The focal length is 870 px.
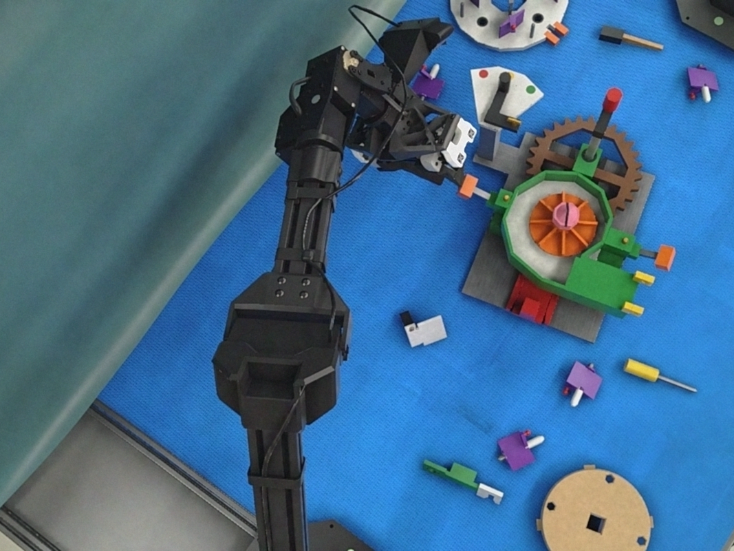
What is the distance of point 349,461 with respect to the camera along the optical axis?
3.314ft

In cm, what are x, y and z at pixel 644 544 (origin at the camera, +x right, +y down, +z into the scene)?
(29.7, 28.7, 93.6)

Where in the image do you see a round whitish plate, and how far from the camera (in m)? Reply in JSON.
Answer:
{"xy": [516, 34], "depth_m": 1.118}

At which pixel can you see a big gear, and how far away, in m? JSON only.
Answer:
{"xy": [598, 173], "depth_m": 1.042}

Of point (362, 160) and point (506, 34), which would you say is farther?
point (506, 34)

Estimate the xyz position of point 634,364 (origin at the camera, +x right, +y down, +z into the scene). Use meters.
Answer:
(0.303, 0.100, 0.992)

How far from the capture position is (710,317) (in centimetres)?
101.4

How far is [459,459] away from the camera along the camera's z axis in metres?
1.000

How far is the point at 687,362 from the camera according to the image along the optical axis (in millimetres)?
1004

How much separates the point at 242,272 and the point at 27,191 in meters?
0.347

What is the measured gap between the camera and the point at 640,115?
42.69 inches

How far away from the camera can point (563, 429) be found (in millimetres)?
997

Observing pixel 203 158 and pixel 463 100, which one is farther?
pixel 463 100

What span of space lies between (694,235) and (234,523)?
24.88 inches

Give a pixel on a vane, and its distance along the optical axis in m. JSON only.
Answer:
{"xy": [586, 379], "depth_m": 0.996}

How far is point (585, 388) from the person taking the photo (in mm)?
993

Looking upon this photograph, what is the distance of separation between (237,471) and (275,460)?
1.112 ft

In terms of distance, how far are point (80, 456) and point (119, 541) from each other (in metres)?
0.110

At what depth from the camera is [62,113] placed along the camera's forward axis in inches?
29.70

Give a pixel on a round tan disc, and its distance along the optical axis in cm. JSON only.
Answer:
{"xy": [567, 518], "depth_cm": 94.8}

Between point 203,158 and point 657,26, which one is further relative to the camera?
point 657,26
